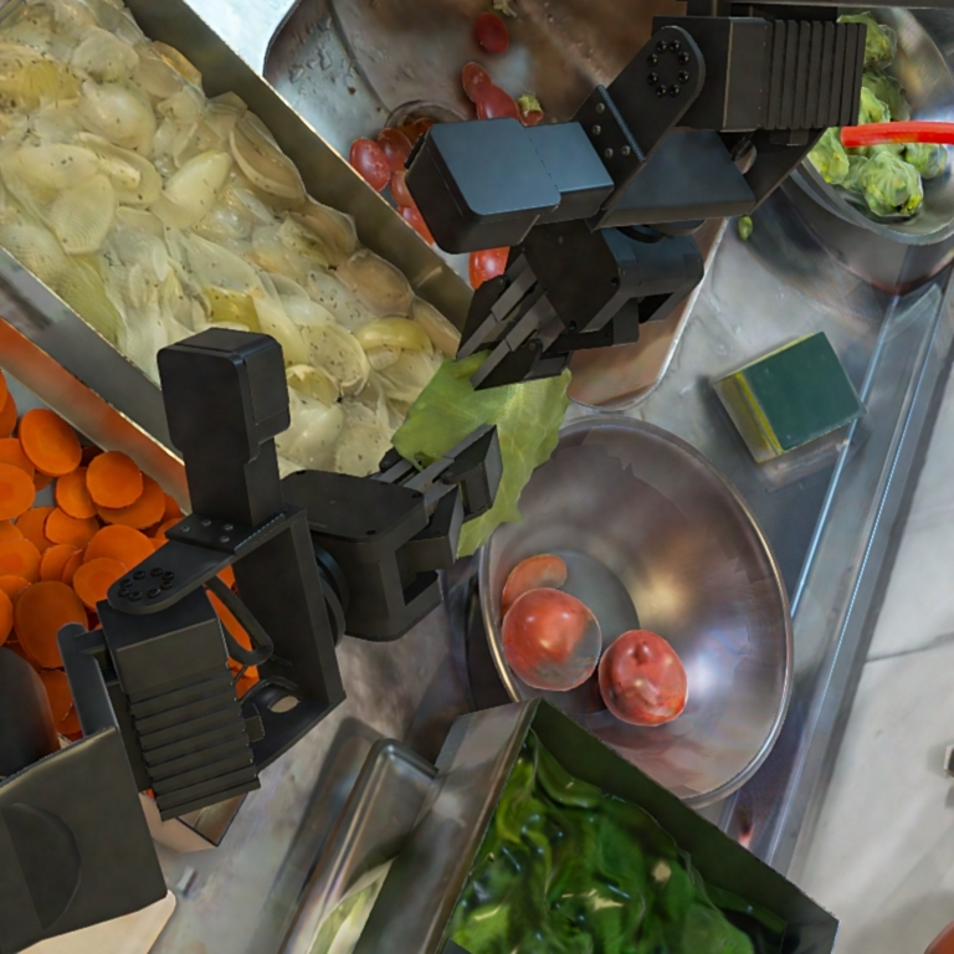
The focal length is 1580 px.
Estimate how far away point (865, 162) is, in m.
1.34
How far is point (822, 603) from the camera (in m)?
1.19
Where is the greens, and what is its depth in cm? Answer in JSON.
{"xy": [630, 916], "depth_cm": 88.3}
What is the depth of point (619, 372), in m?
1.23
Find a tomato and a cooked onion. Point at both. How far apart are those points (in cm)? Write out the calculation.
Tomato: at (656, 690), depth: about 102.8 cm
Cooked onion: at (39, 181), depth: about 88.3 cm
Offset across the image: about 47.2 cm
Depth offset = 102.8 - 88.3 = 14.5 cm
Distance = sqrt(offset across the image^2 + depth offset^2) = sqrt(47.2^2 + 14.5^2) = 49.4 cm
